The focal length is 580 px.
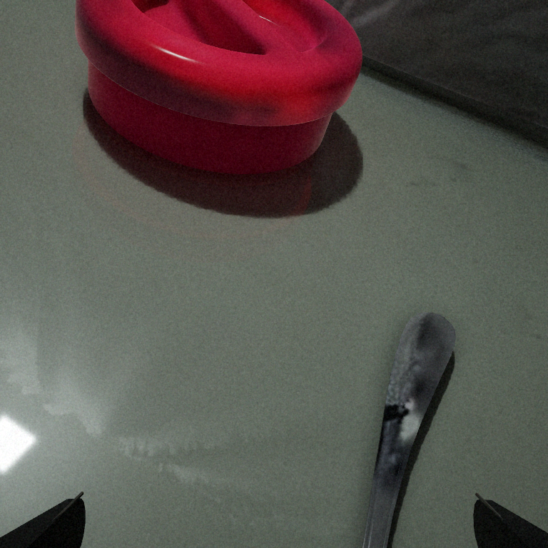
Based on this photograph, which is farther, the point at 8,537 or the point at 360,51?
the point at 360,51

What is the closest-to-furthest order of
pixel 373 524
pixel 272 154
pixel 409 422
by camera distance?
pixel 373 524 → pixel 409 422 → pixel 272 154

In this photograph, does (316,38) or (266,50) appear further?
(316,38)

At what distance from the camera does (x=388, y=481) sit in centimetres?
17.8

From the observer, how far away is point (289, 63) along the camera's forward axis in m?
0.248

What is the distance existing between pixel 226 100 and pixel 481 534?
0.630 ft

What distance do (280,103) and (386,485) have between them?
0.506ft

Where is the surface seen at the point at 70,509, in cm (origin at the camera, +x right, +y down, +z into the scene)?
(-3.0, 3.4, 8.5)

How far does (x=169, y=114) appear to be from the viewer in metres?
0.250

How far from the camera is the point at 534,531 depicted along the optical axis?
7.5cm

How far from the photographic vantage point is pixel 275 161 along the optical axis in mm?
277

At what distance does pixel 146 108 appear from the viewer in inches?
9.94

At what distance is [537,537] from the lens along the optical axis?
0.073 meters

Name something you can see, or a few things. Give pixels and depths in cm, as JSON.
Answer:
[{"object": "metal spoon", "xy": [423, 341], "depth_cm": 22.4}]

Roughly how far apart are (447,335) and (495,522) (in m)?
0.153

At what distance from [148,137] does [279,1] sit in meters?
0.114

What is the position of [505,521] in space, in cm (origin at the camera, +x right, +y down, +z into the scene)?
(3.1, 3.3, 7.9)

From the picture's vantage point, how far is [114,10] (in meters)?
0.243
